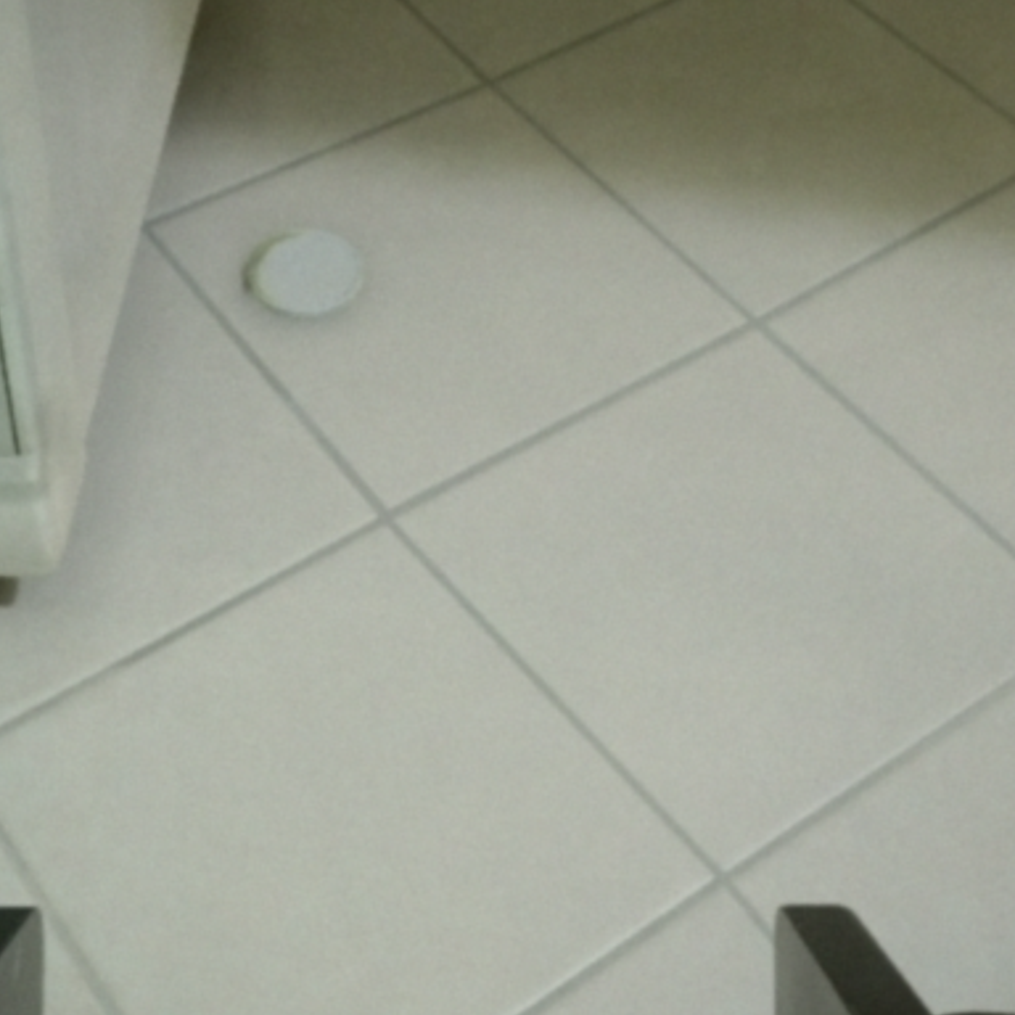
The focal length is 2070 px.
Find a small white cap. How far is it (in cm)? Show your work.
Pixel: (310, 268)
Edges: (246, 273), (362, 273)
Size in the image = 362 − 246 = 116 px
Physical size ≈ 2.8 cm
Depth = focal length × physical size ÷ size in the image = 2070 × 2.8 ÷ 116 = 50.0 cm
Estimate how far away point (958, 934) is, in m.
0.399
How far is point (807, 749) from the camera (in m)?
0.426
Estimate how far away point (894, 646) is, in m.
0.444
